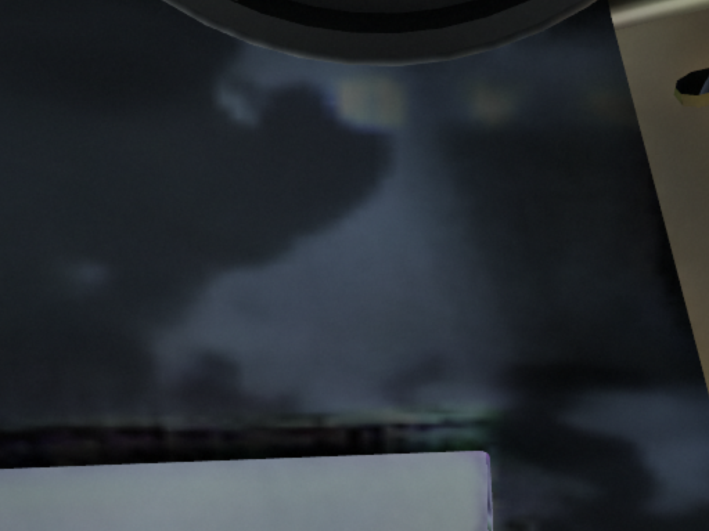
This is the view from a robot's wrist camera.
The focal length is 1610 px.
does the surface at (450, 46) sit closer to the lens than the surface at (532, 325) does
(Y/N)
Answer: Y
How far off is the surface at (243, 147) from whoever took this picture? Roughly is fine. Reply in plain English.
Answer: 15 cm.
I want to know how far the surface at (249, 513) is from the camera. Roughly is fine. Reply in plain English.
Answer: About 15 cm from the camera.
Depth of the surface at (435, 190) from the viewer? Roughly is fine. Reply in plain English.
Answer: 15 cm or so.
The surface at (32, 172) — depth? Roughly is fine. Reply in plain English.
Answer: Around 15 cm.
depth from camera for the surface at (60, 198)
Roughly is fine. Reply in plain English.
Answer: Maybe 15 cm.
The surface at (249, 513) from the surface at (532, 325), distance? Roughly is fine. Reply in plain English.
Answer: Looks like 3 cm.
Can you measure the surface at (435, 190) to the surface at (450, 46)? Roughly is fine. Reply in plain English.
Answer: My estimate is 5 cm.
